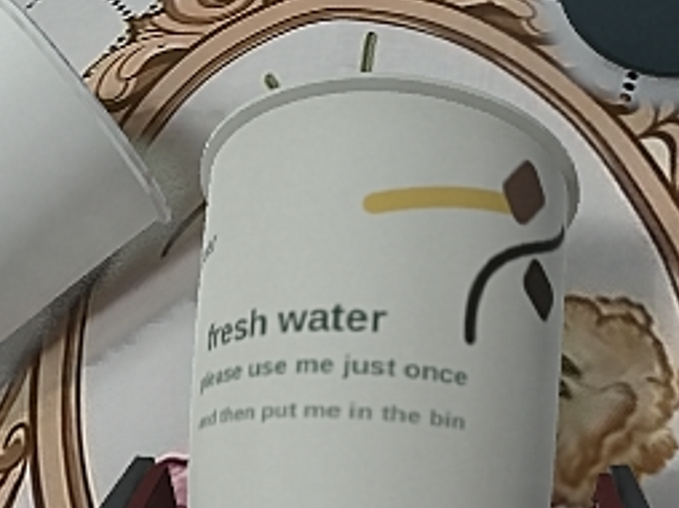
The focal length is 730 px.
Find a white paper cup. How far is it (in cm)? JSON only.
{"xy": [391, 362], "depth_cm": 9.2}
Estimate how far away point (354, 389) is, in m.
0.090
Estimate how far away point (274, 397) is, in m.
0.091
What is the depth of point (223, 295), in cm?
10.4
